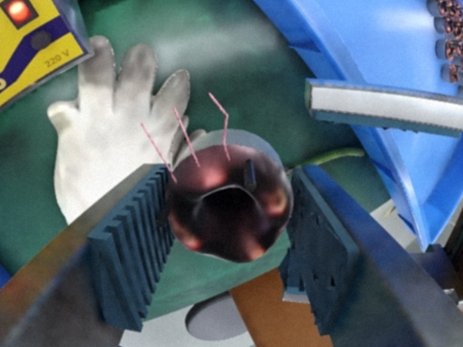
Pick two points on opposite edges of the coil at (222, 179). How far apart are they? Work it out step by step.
Physical size ≈ 3.2 cm
Opposite edges: (164, 206), (278, 155)
Size in pixels = √((278 - 164)² + (206 - 155)²) = 125 px
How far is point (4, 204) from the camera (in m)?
0.156
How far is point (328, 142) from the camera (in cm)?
26.8
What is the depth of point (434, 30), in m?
0.277
